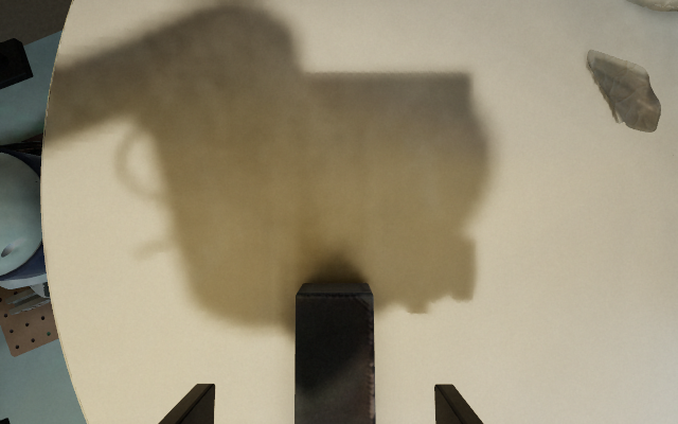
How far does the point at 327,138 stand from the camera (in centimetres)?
18.6

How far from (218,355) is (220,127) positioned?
0.168 metres

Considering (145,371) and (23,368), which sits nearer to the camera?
(145,371)

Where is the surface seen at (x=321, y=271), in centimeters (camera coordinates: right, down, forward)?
(-1.3, 4.4, 18.1)

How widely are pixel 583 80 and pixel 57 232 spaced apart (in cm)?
41.0

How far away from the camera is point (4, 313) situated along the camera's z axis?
1.232 ft

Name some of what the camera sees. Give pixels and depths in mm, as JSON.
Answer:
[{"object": "black eraser block", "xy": [345, 323], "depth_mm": 151}]

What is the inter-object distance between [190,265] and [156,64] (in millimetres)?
156

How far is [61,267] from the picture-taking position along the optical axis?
7.22 inches

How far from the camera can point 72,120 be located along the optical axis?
0.619 ft

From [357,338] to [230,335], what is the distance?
96 millimetres

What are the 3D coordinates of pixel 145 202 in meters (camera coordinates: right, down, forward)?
(-0.145, -0.007, 0.185)

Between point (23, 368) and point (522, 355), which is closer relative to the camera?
point (522, 355)

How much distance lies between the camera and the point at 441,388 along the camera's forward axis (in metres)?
0.091

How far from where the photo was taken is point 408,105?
0.186 meters

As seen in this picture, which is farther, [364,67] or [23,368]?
[23,368]

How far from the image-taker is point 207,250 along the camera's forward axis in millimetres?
183

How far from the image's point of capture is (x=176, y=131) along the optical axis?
7.37 inches
